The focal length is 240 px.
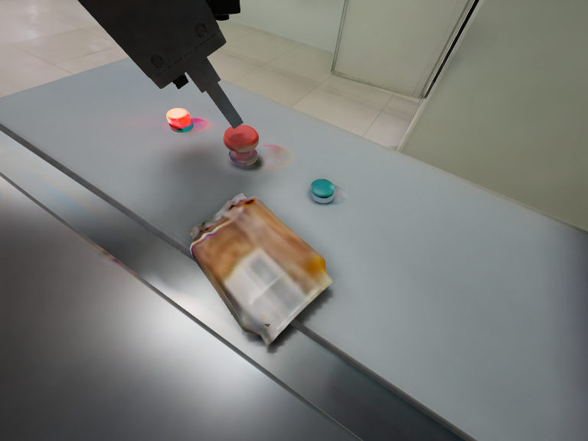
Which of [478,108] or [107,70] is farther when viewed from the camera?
[478,108]

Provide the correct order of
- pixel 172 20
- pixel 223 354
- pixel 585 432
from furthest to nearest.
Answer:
1. pixel 585 432
2. pixel 223 354
3. pixel 172 20

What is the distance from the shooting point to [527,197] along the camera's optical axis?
1.209 metres

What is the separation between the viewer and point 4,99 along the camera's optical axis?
11.88 inches

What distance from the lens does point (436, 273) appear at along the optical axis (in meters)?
0.208

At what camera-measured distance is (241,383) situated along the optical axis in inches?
4.65

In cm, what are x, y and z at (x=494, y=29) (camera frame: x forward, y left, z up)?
(88.5, -75.4, 71.9)

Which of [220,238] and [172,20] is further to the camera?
[220,238]

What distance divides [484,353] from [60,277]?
0.289 metres

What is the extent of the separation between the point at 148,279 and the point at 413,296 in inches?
8.35

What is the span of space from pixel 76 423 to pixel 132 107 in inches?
13.47

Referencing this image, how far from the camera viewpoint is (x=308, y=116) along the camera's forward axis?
0.340 metres

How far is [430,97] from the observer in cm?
113.2

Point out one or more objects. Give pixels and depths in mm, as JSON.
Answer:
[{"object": "red stop button", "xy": [231, 138], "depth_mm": 243}, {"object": "wrapped bread packet", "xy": [253, 268], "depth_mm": 167}, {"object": "green button", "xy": [322, 191], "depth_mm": 239}]

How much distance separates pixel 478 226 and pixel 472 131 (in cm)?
119.8

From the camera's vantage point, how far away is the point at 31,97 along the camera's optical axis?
0.309 metres

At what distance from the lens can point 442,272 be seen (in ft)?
0.688

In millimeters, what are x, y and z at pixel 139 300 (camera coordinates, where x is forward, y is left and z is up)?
(137, 90, -47)
